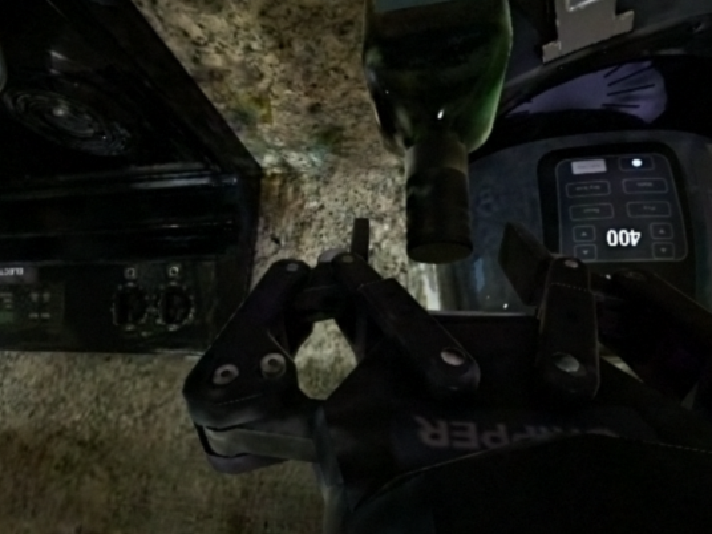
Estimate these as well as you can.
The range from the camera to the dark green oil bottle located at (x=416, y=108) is 164 millimetres.
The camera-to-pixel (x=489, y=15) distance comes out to 154 millimetres.
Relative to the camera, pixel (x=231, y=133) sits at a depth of 548 millimetres.
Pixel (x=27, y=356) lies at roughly 638 millimetres from the camera.
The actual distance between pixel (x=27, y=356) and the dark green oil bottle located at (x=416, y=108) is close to 816 millimetres.
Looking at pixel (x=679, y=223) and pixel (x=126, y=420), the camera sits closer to pixel (x=679, y=223).
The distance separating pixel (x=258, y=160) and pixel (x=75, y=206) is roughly 330 millimetres.
